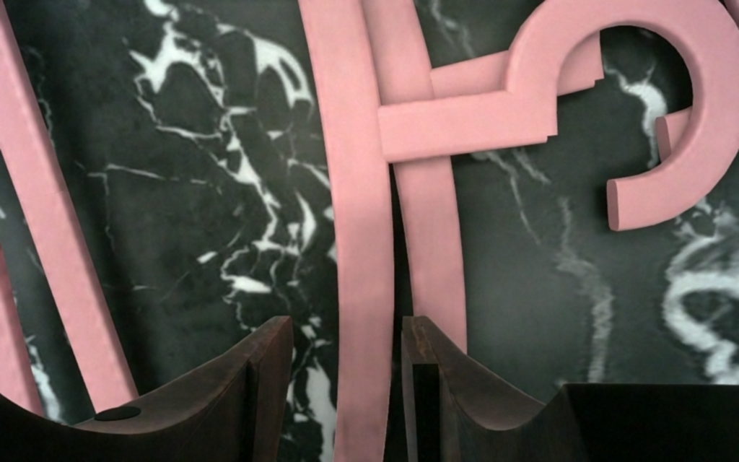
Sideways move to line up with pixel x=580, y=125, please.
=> 7.1 cm to the right.
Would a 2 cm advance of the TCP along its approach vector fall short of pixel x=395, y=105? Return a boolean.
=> True
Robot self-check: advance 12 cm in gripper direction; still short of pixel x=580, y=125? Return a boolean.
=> False
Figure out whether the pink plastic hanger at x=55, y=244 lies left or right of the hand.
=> Left.
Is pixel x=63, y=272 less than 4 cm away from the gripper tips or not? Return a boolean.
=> False
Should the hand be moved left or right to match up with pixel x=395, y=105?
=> Right.
